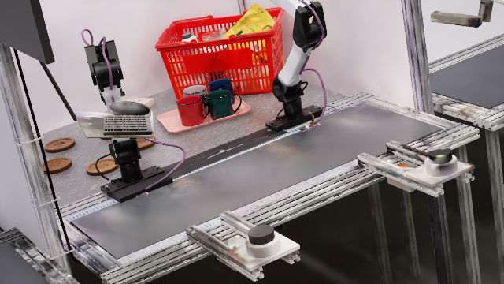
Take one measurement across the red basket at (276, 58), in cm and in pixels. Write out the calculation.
Actual size ≈ 45.0 cm
Opposite edges: (163, 61), (282, 49)
Apparent size = √((282 - 163)² + (61 - 49)²) = 120 px
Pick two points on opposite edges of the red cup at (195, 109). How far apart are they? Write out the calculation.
Actual size ≈ 11.6 cm
Opposite edges: (178, 114), (210, 106)
Apparent size = √((210 - 178)² + (114 - 106)²) = 33 px
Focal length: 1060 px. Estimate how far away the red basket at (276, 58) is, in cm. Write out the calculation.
Distance from the camera = focal length × actual size / apparent size = 1060 × 45.0 / 120 = 397.5 cm
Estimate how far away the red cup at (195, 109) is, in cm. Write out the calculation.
Distance from the camera = focal length × actual size / apparent size = 1060 × 11.6 / 33 = 372.6 cm
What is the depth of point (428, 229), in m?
4.32
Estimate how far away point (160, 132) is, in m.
3.70
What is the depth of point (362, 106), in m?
3.57
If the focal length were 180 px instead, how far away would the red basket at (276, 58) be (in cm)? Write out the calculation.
Distance from the camera = focal length × actual size / apparent size = 180 × 45.0 / 120 = 67.5 cm
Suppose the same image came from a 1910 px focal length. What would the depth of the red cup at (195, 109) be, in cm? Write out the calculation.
Distance from the camera = focal length × actual size / apparent size = 1910 × 11.6 / 33 = 671.4 cm
